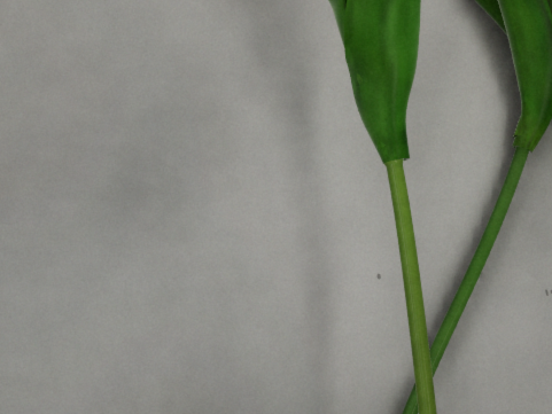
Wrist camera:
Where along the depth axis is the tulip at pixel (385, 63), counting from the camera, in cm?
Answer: Approximately 19.2 centimetres
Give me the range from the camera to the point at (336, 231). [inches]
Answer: Approximately 10.3 inches
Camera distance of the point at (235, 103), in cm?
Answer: Approximately 27.8 centimetres
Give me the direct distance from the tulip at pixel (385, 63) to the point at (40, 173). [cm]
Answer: Approximately 14.9 centimetres
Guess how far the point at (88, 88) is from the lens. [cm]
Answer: Approximately 28.1 centimetres
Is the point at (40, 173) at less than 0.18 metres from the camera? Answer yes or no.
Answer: No
